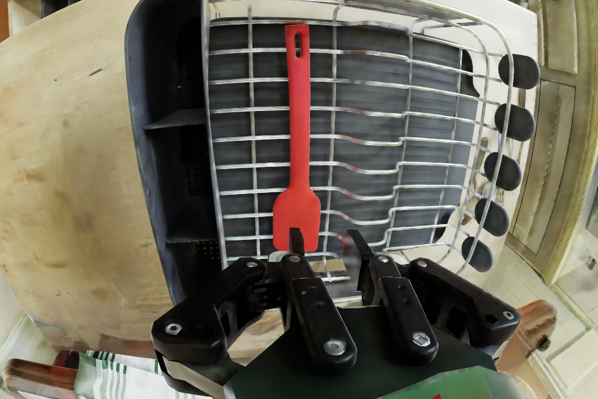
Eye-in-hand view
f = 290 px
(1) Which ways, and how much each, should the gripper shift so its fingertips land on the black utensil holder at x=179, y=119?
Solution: 10.2 cm to the left, 7.2 cm up, 6.3 cm forward
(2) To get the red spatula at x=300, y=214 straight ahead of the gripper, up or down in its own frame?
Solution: down
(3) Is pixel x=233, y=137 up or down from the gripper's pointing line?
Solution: up
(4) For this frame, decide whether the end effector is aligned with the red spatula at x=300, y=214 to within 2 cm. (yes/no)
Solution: no
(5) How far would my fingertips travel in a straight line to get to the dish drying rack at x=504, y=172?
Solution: 26.4 cm
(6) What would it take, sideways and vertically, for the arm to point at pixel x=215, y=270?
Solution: 10.2 cm to the left, 10.8 cm down
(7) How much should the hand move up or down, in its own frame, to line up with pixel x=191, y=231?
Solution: 2.3 cm down
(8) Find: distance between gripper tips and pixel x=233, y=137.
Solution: 16.9 cm
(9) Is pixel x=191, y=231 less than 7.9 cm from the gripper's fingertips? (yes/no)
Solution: no
